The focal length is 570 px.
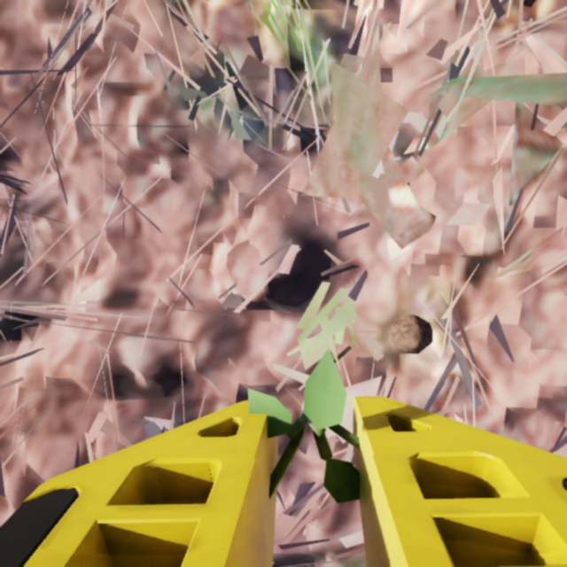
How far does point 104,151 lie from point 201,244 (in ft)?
0.15

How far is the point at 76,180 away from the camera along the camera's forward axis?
0.666 ft

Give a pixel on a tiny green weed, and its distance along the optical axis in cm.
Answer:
(323, 409), 7.7 cm

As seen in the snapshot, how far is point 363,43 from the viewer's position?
193mm

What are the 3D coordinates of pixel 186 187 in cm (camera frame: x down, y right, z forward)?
(-3.4, -3.4, 20.2)

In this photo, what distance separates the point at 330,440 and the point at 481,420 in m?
0.05

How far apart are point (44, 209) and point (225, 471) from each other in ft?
0.55

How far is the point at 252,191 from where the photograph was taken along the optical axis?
20.0 centimetres

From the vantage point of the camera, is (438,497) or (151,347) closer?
(438,497)

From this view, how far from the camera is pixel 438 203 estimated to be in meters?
0.20

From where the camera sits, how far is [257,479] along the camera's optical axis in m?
0.07

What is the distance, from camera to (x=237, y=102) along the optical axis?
186 mm

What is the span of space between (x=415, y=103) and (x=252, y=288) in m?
0.08

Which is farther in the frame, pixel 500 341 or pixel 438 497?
pixel 500 341

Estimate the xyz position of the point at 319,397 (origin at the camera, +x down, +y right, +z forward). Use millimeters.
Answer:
(15, 5, 76)

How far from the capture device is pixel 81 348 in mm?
191

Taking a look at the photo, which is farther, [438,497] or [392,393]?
[392,393]

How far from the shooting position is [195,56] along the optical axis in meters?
0.19
